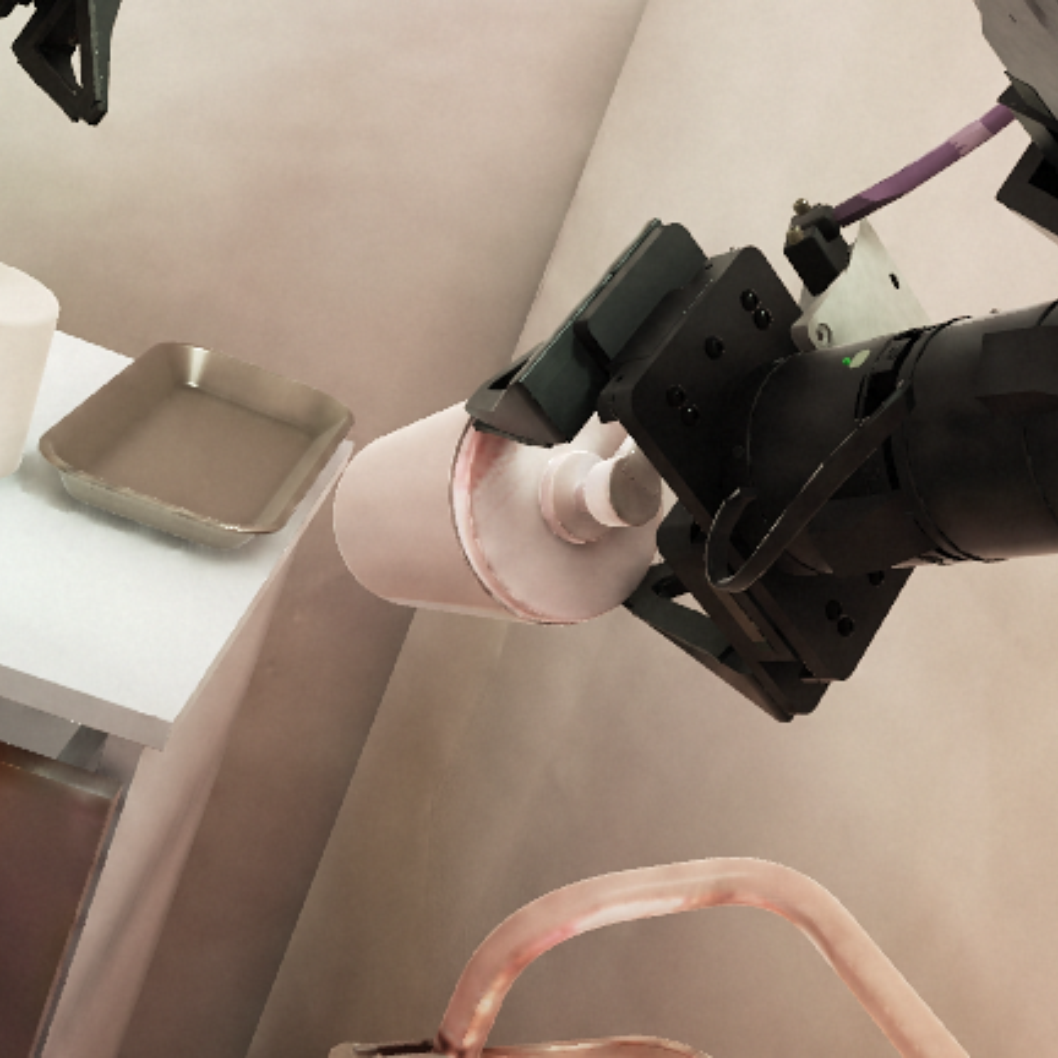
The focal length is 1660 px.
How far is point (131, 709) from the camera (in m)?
0.65
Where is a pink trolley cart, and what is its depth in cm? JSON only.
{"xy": [682, 887], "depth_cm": 67.8}
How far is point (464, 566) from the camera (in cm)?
48.0
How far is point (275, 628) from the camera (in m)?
1.25
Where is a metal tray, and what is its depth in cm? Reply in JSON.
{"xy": [233, 434], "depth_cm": 91.9}
